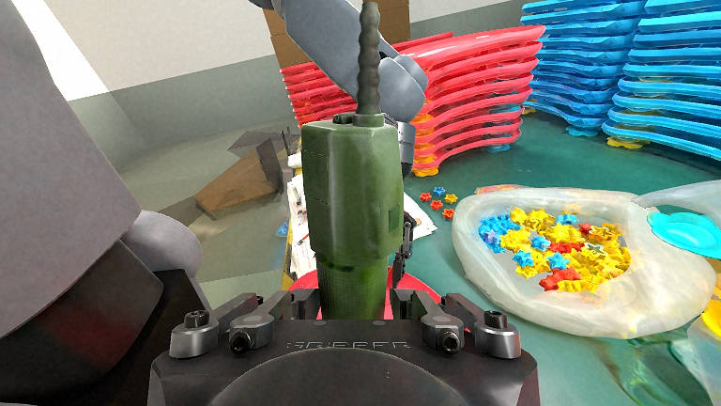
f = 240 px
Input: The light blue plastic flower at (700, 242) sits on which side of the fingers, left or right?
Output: right
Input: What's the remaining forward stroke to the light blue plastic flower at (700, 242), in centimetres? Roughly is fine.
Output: 11
